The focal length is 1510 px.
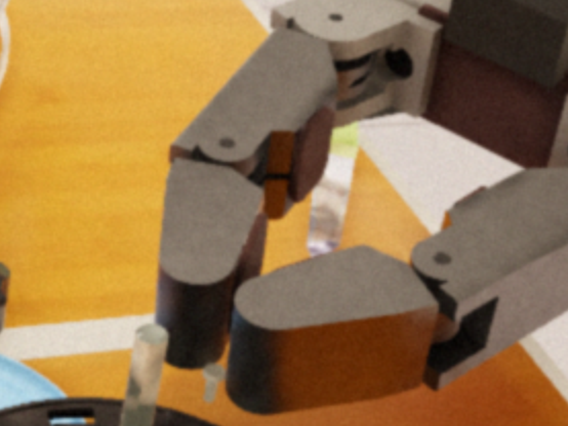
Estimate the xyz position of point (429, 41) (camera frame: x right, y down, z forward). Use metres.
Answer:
(0.048, -0.057, 0.507)

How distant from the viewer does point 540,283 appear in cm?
43.3

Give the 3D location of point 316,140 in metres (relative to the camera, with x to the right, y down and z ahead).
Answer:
(0.010, -0.023, 0.470)

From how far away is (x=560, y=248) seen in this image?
0.43m

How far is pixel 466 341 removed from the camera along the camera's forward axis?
434 mm

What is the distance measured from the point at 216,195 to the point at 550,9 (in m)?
0.12

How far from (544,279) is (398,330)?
0.174 ft

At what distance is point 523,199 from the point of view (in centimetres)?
44.1

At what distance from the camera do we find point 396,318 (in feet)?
1.32

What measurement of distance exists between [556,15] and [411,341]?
0.12 meters

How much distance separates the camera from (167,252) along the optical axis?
0.41m

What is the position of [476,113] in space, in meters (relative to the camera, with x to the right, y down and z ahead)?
(0.065, -0.034, 0.518)

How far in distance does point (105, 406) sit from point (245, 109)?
0.10 meters

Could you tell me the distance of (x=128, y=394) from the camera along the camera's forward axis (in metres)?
0.37

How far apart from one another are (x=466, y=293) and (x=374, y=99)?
0.13 m

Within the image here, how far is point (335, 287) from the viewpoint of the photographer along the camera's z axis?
406 mm

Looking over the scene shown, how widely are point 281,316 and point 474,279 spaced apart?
55mm

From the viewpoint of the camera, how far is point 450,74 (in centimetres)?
51.6
